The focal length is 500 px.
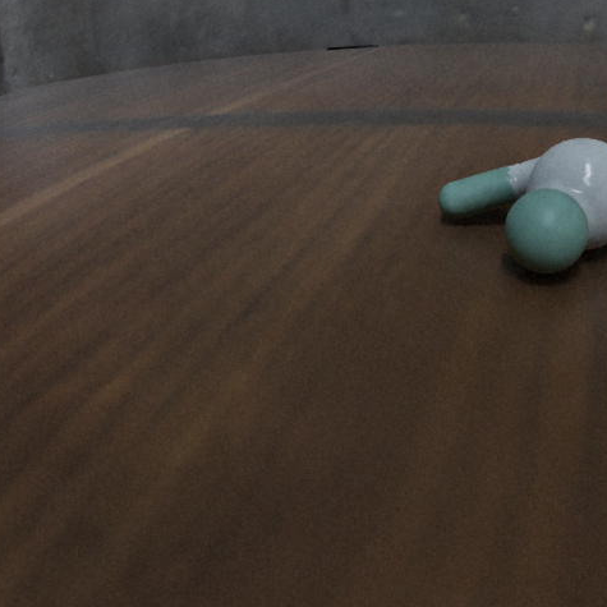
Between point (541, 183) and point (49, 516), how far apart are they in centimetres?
7.2

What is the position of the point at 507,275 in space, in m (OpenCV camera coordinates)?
(0.028, -0.003, 0.066)

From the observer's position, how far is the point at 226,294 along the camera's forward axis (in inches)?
2.93

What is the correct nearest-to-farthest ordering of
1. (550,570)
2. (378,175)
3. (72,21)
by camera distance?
(550,570) < (378,175) < (72,21)

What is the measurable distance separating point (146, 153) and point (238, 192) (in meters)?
0.06

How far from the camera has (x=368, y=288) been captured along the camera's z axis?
0.229 feet

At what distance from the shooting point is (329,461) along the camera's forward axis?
0.05 metres

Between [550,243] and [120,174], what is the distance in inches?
4.71

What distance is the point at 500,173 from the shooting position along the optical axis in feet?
0.24

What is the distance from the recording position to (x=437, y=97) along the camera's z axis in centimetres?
16.5

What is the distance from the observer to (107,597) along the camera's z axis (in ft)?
0.12

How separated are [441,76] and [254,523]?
0.21 m

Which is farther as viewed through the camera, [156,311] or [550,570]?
[156,311]

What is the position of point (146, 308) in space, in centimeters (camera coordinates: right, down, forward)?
(-2.4, 0.2, 7.4)

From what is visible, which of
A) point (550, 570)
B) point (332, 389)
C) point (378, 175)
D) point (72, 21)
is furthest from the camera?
point (72, 21)

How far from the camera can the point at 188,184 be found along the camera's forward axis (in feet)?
0.39

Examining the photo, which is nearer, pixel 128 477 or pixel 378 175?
pixel 128 477

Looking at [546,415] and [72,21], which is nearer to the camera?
[546,415]

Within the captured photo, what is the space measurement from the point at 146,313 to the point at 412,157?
2.86 inches

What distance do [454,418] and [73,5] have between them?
0.62 m

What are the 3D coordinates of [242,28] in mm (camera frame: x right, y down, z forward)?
(-63, -234, 393)

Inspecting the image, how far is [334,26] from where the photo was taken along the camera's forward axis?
0.35 metres

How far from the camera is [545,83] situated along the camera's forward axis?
169mm
